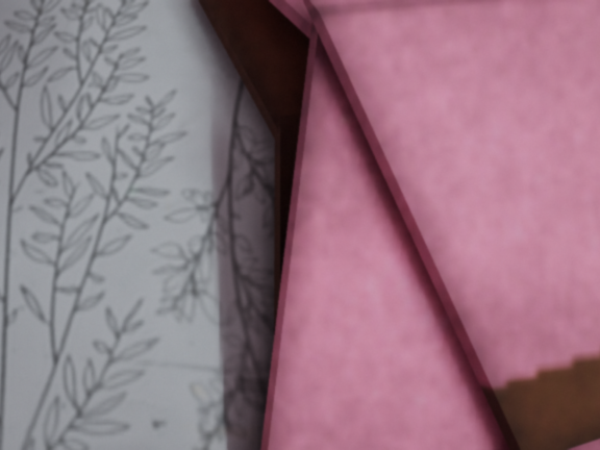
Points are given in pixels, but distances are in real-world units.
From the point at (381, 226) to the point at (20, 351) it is 72 mm.
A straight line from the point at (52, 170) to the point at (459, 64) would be 82 mm long.
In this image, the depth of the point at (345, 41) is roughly 88 mm.
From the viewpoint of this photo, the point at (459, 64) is 88 mm away.
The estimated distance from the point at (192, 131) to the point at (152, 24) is 27 mm.
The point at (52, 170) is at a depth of 116 mm.
